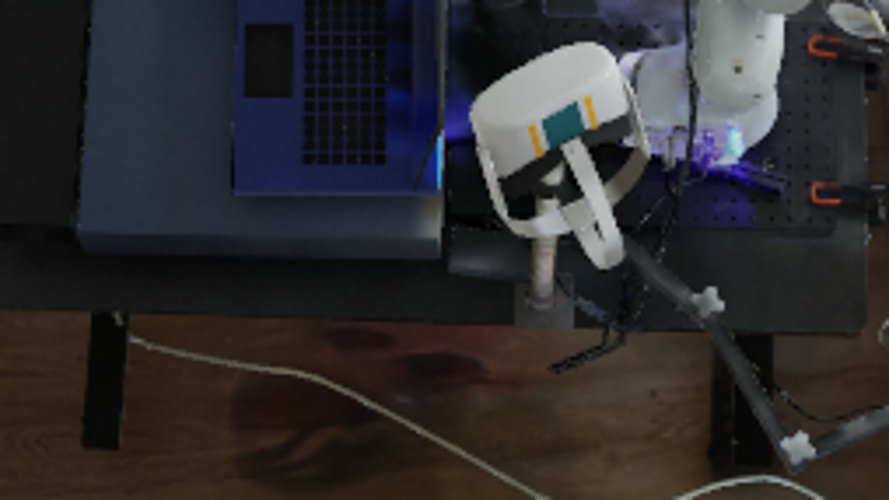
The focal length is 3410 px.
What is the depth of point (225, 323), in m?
5.437
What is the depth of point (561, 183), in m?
4.103
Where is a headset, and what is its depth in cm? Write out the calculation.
Location: (554, 99)
Edge pixels: (490, 185), (647, 141)
Size in the image = √((647 − 490)² + (185 − 141)²) = 163 px
Physical size ≈ 19.9 cm
Depth = focal length × physical size ÷ size in the image = 3410 × 19.9 ÷ 163 = 416.3 cm
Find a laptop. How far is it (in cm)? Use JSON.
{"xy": [302, 68], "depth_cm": 458.5}
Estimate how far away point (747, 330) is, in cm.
457.3
